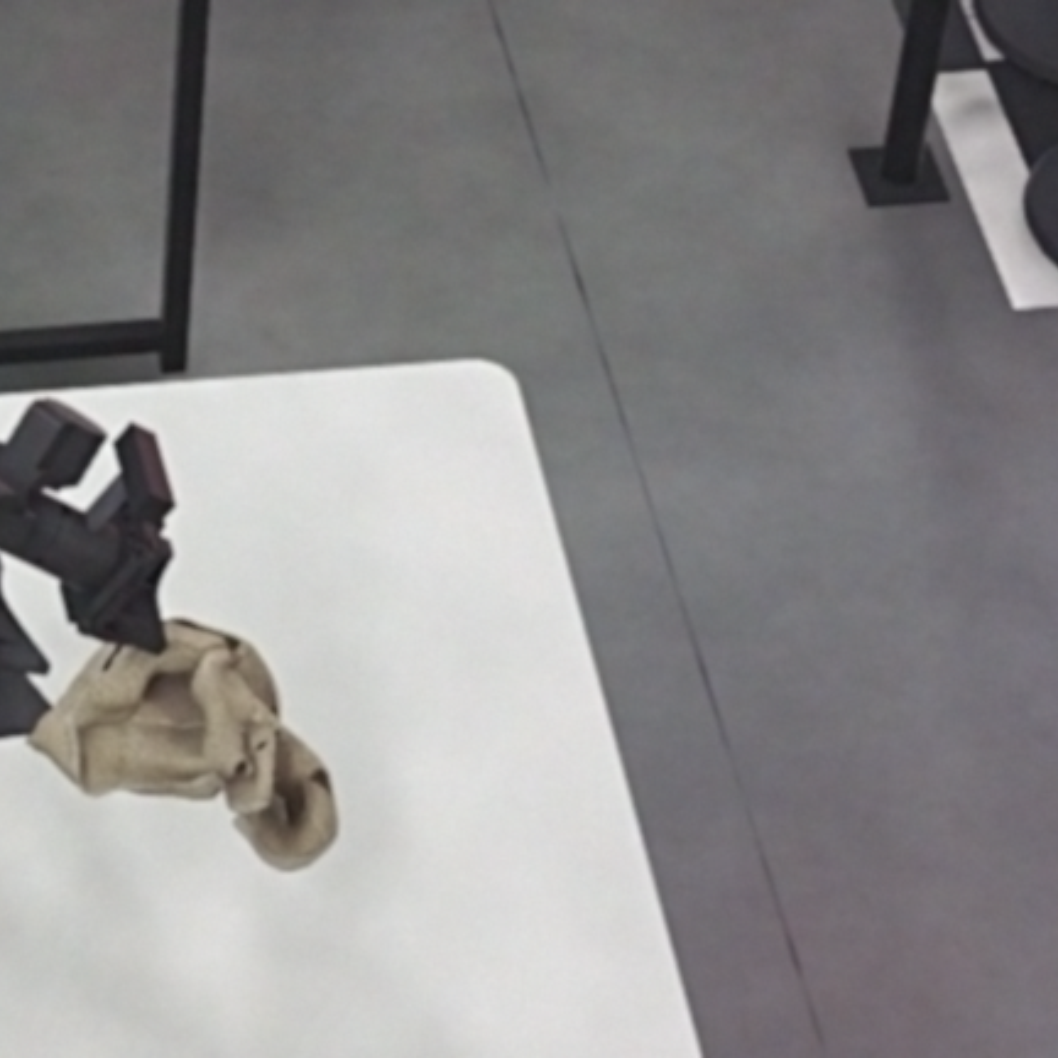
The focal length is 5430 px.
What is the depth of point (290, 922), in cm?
449.6
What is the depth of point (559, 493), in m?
6.00
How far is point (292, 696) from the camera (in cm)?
467.7
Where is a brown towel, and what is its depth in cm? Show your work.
Pixel: (280, 799)
Opposite edges: (73, 680), (330, 781)
Apparent span = √((330 − 73)² + (781 − 680)²) = 276 px
Actual span ≈ 22.9 cm
Distance from the camera = focal length × actual span ÷ apparent span = 5430 × 22.9 ÷ 276 = 450.5 cm
